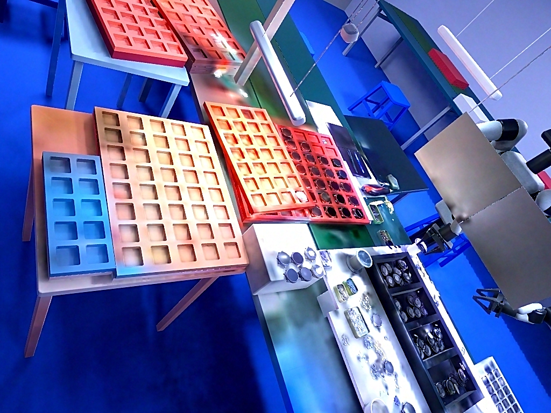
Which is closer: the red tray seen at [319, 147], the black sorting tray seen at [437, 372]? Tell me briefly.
That would be the black sorting tray.
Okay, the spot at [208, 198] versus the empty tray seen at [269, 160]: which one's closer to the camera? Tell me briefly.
The closer one is the spot at [208, 198].
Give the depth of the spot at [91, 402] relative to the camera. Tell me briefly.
The spot at [91, 402] sits about 1.33 meters away.
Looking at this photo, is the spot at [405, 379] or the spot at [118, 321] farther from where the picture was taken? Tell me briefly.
The spot at [118, 321] is deeper.
